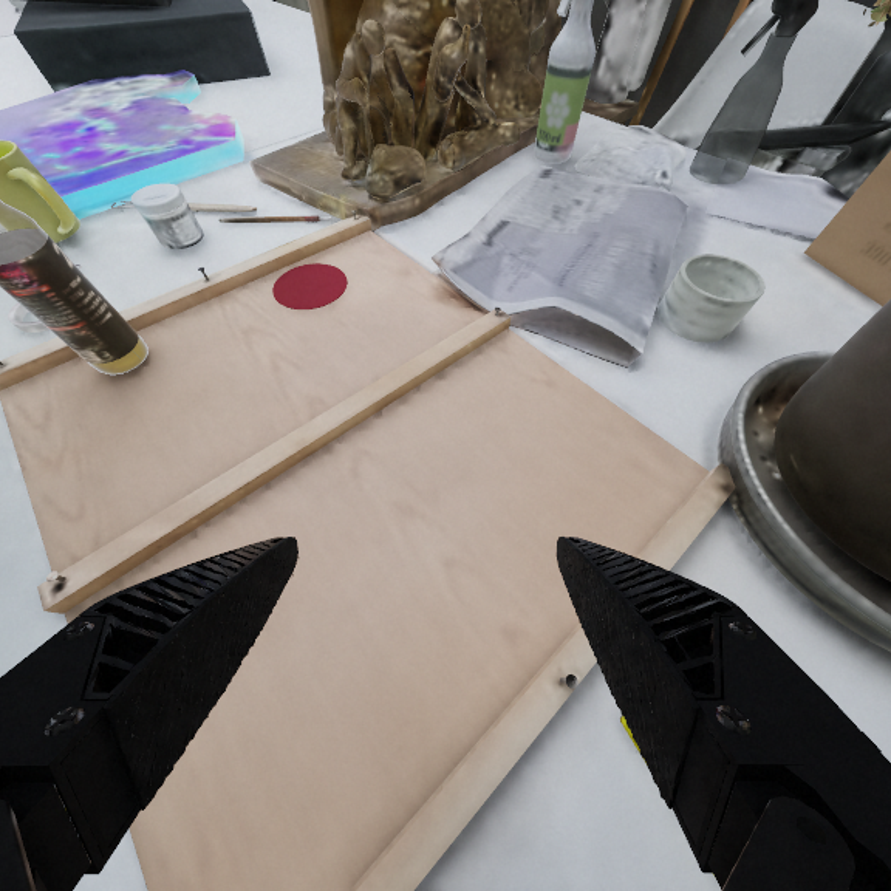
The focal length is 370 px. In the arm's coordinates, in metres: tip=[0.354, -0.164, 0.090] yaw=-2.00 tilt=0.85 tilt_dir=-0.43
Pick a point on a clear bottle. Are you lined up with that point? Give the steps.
Clear bottle: at (64, 297)
Spot straight below the gripper: (439, 587)
Gap right in the image ≈ -0.322 m
Gap up in the image ≈ 0.218 m
Image right, in the arm's axes = (cos(yaw), sin(yaw)) = (cos(-2.00), sin(-2.00)) = (-0.416, -0.909)
Image up, in the arm's axes = (-sin(yaw), cos(yaw)) = (0.909, -0.416)
Move = gap right × image right + gap up × image up = -0.322 × (-0.416, -0.909) + 0.218 × (0.909, -0.416) = (0.332, 0.202) m
New position = tip + move = (0.354, -0.164) + (0.332, 0.202) = (0.686, 0.038) m
Distance to move = √(0.332² + 0.202²) = 0.389 m
Lined up (within 0.02 m)? 0.389 ≥ 0.02, so no
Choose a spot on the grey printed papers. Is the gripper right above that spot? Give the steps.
Grey printed papers: at (591, 263)
Spot straight below the gripper: (439, 587)
Gap right in the image ≈ 0.178 m
Gap up in the image ≈ 0.368 m
Image right, in the arm's axes = (cos(yaw), sin(yaw)) = (cos(-2.00), sin(-2.00)) = (-0.416, -0.909)
Image up, in the arm's axes = (-sin(yaw), cos(yaw)) = (0.909, -0.416)
Move = gap right × image right + gap up × image up = 0.178 × (-0.416, -0.909) + 0.368 × (0.909, -0.416) = (0.260, -0.315) m
New position = tip + move = (0.354, -0.164) + (0.260, -0.315) = (0.614, -0.479) m
Distance to move = √(0.260² + (-0.315)²) = 0.408 m
Lined up (within 0.02 m)? 0.408 ≥ 0.02, so no
